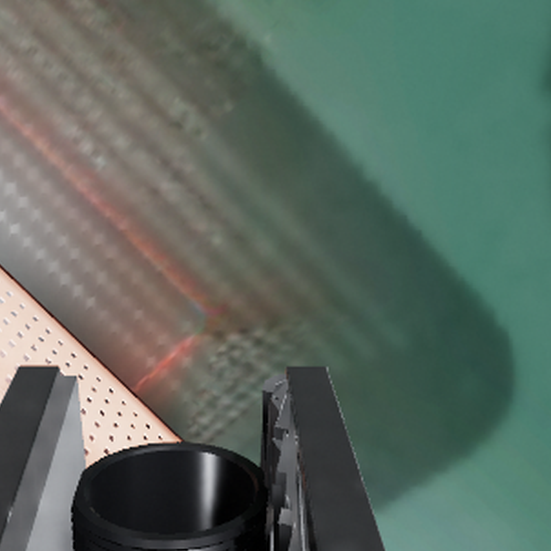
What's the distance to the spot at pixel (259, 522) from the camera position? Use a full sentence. The estimated depth of the spot at pixel (259, 522) from the camera is 110 millimeters.
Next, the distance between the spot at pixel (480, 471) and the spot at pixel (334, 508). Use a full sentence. A string stretched from the spot at pixel (480, 471) to the spot at pixel (334, 508) would measure 187 millimeters.
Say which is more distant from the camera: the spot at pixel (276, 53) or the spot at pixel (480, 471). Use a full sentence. From the camera's viewpoint, the farther of the spot at pixel (276, 53) and the spot at pixel (480, 471) is the spot at pixel (480, 471).
